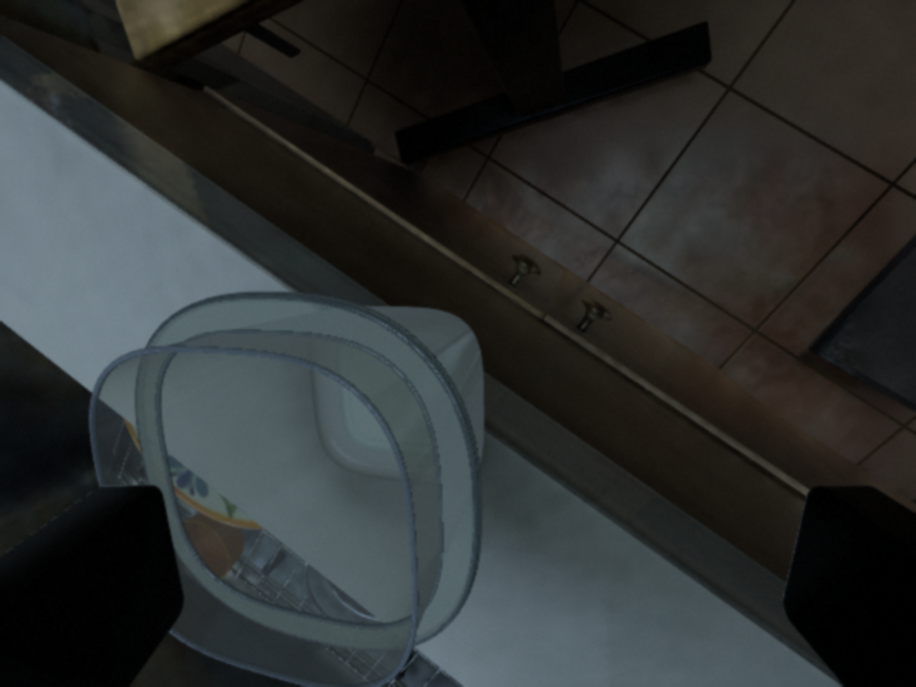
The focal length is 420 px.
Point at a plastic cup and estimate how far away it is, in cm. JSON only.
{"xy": [251, 464], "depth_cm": 10.9}
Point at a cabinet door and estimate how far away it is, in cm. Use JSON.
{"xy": [517, 282], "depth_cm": 39.9}
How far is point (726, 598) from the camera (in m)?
0.12
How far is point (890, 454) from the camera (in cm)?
88.5
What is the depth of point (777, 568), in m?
0.20
